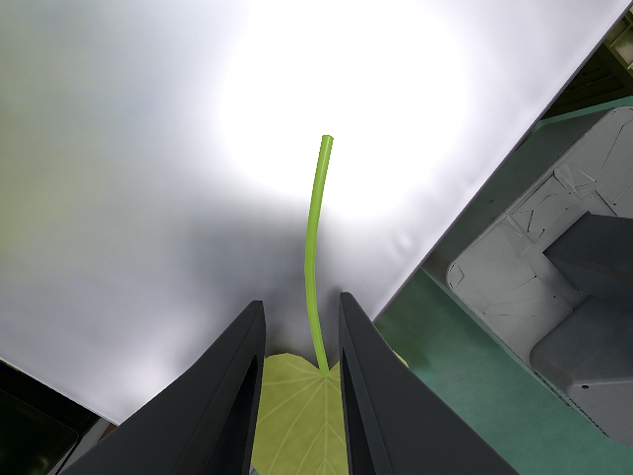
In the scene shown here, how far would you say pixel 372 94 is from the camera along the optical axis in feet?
0.30

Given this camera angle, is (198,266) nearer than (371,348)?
No

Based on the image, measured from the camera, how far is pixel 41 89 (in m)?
0.09

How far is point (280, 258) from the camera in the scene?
0.10 meters

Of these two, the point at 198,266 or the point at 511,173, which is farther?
the point at 511,173

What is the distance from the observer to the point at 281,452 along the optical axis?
10.0 cm

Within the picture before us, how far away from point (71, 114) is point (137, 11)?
35mm

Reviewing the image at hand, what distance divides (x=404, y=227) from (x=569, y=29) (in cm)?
7.3

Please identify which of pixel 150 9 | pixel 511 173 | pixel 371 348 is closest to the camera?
pixel 371 348

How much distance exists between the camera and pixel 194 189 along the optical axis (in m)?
0.10

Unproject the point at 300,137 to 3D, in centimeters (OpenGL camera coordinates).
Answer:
(-0.5, 3.0, -9.4)

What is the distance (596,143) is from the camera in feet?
2.04

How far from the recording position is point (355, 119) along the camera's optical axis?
94mm

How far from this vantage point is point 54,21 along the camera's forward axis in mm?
88

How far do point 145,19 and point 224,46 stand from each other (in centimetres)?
2.3

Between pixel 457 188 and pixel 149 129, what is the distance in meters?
0.09

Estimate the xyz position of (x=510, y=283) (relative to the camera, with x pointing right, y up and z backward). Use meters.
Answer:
(0.411, -0.098, -0.665)

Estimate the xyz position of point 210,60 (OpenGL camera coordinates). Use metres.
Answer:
(-0.030, 0.050, -0.090)

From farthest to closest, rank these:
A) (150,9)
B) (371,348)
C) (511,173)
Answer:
(511,173) > (150,9) > (371,348)

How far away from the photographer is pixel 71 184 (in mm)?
95

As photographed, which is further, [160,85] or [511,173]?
[511,173]

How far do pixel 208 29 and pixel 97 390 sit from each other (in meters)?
0.12

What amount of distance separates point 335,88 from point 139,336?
10.0 cm
